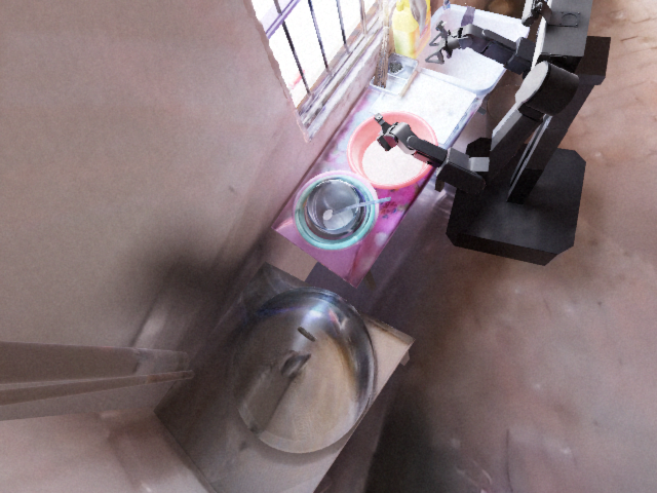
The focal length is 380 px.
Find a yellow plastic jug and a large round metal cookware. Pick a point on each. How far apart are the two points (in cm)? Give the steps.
Yellow plastic jug: pixel (414, 41), depth ≈ 174.1 cm
Large round metal cookware: pixel (276, 374), depth ≈ 137.3 cm
Offset in the image plane ≈ 151.5 cm
Depth offset = 174.1 - 137.3 = 36.8 cm
Total distance = sqrt(offset in the image plane^2 + depth offset^2) = sqrt(151.5^2 + 36.8^2) = 155.9 cm
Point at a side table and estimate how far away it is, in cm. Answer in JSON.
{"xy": [216, 443], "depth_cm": 146.4}
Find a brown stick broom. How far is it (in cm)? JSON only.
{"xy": [380, 75], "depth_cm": 175.6}
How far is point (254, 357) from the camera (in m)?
1.469
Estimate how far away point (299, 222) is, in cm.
151.5
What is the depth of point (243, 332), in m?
1.555
